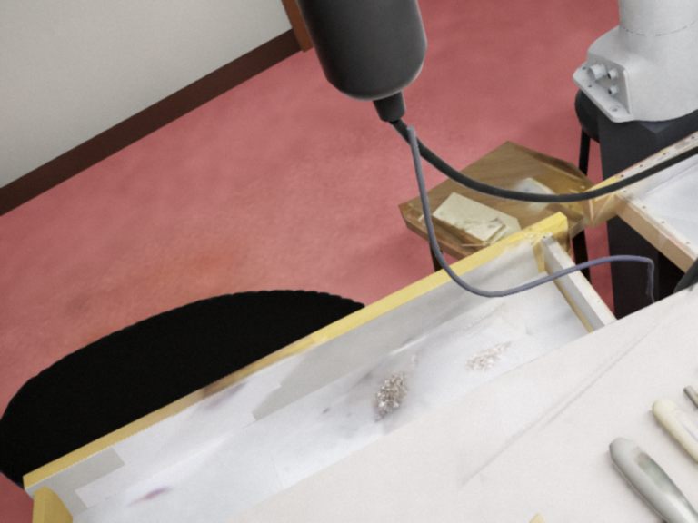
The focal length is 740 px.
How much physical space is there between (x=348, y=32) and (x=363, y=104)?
217.3 cm

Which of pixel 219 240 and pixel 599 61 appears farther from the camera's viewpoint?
pixel 219 240

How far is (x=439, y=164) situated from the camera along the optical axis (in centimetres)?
70.8

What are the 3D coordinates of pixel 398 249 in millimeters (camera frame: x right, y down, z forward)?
(146, -36, 2177)

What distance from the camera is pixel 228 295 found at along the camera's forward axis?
1640 mm

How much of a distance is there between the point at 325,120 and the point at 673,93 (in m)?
1.687

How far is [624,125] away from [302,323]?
72.1 cm

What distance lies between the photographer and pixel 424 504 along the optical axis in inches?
26.26

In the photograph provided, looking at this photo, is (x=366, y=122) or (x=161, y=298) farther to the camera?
(x=366, y=122)

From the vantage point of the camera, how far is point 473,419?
70.5cm

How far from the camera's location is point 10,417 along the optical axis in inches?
62.63

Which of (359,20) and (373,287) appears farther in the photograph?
(373,287)

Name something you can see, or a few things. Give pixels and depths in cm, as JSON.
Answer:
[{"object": "grey handled file", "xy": [657, 488], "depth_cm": 59.4}, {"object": "black flexible cable", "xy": [637, 177], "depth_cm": 95.9}]

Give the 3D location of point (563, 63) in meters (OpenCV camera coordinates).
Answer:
(0.725, -0.670, 2.489)

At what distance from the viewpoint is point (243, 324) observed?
5.133 ft

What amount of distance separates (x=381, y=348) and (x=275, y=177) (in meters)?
1.522

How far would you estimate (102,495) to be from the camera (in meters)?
1.095

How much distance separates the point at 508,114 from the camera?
2407mm
